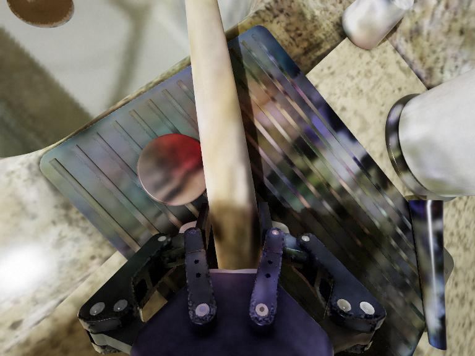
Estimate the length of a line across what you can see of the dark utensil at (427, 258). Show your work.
True size ≈ 17.3 cm
Edges: (426, 200), (429, 344)
Size in pixels = √((429 - 426)² + (344 - 200)²) = 144 px
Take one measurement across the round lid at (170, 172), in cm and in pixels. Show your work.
True size ≈ 6.8 cm
Edges: (165, 134), (175, 205)
Size in pixels = √((175 - 165)² + (205 - 134)²) = 72 px
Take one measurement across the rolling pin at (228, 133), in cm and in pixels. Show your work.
True size ≈ 3.7 cm
Edges: (199, 137), (244, 131)
Size in pixels = √((244 - 199)² + (137 - 131)²) = 45 px
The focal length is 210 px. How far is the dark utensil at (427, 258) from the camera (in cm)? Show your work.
Distance from the camera = focal length · true size / size in pixels = 210 · 17.3 / 144 = 25.2 cm
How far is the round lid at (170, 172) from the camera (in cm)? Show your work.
Distance from the camera = focal length · true size / size in pixels = 210 · 6.8 / 72 = 19.8 cm
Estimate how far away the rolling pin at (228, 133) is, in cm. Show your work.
Distance from the camera = focal length · true size / size in pixels = 210 · 3.7 / 45 = 17.3 cm
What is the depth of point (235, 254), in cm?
15.6
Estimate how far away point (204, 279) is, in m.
0.102
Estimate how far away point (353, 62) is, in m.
0.307
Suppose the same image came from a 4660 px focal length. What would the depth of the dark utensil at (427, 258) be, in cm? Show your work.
Distance from the camera = focal length · true size / size in pixels = 4660 · 17.3 / 144 = 559.8 cm
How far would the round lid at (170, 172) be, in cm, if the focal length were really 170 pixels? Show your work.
Distance from the camera = focal length · true size / size in pixels = 170 · 6.8 / 72 = 16.1 cm
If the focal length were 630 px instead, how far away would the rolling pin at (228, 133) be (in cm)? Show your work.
Distance from the camera = focal length · true size / size in pixels = 630 · 3.7 / 45 = 51.8 cm
